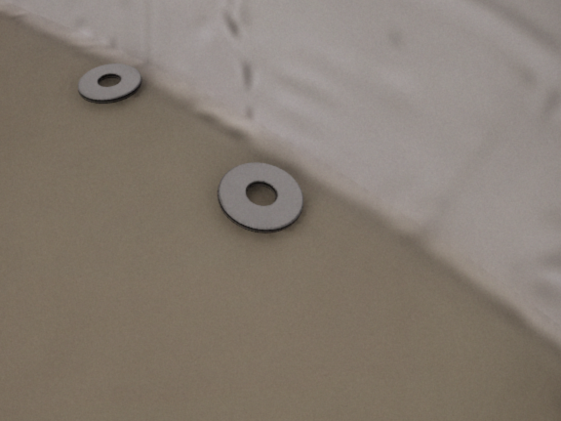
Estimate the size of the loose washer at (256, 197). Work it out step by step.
True size ≈ 2.0 cm
Edge pixels: (217, 197), (303, 197)
Size in the image = 303 - 217 = 86 px
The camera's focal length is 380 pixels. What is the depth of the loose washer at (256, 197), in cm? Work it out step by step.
Distance from the camera = focal length · true size / size in the image = 380 · 2.0 / 86 = 8.8 cm
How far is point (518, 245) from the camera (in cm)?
7.9
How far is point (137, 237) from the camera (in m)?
0.078
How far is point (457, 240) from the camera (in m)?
0.091
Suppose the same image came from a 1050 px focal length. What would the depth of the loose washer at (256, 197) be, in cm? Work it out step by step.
Distance from the camera = focal length · true size / size in the image = 1050 · 2.0 / 86 = 24.4 cm
